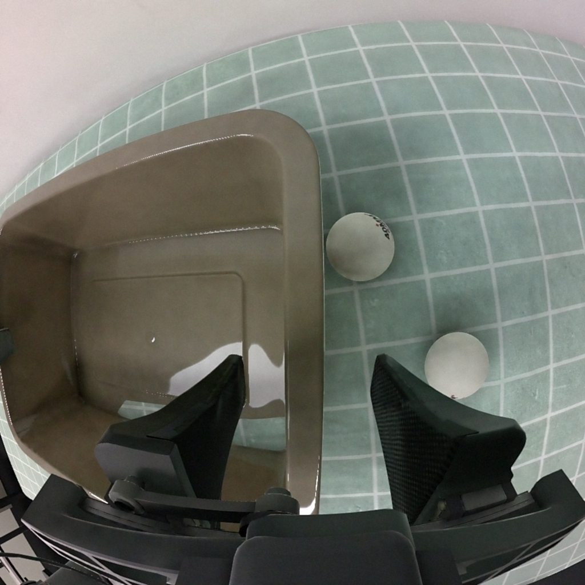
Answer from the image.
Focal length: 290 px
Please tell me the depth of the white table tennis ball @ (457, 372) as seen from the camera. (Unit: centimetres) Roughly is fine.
Its depth is about 13cm.

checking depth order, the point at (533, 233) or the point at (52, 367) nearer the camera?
It looks like the point at (533, 233) is nearer.

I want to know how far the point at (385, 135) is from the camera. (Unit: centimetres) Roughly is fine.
Looks like 18cm.

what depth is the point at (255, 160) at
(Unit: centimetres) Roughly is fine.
Somewhere near 13cm.

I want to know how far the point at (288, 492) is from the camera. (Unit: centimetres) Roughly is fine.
Somewhere near 5cm.

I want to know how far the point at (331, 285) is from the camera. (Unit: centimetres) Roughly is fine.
Roughly 19cm from the viewpoint.

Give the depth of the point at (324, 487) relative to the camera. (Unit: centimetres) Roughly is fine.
Looks like 19cm.

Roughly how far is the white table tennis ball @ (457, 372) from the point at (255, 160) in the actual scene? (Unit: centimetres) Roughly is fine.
They're about 15cm apart.

